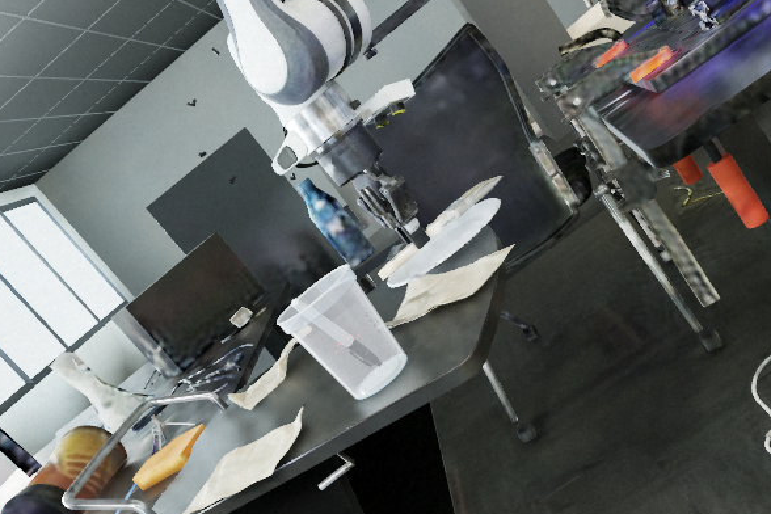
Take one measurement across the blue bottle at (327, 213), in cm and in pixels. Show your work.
Actual span ≈ 38.5 cm
Edge pixels: (301, 181), (365, 260)
Span in pixels = √((365 − 301)² + (260 − 181)²) = 102 px
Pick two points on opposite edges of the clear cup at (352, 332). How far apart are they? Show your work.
Actual span ≈ 7.5 cm
Edge pixels: (317, 359), (378, 313)
Span in pixels = √((378 − 317)² + (359 − 313)²) = 76 px
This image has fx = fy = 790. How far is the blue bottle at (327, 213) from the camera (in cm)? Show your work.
Distance from the camera = focal length × actual span ÷ span in pixels = 790 × 38.5 ÷ 102 = 298.2 cm
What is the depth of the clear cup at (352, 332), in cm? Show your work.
Distance from the camera = focal length × actual span ÷ span in pixels = 790 × 7.5 ÷ 76 = 78.0 cm
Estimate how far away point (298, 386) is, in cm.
101.2
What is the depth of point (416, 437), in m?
1.20
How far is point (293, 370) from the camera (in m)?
1.11
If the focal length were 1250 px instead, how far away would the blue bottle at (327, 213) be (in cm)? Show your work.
Distance from the camera = focal length × actual span ÷ span in pixels = 1250 × 38.5 ÷ 102 = 471.8 cm
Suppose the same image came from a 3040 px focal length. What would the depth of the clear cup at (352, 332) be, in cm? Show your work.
Distance from the camera = focal length × actual span ÷ span in pixels = 3040 × 7.5 ÷ 76 = 300.0 cm
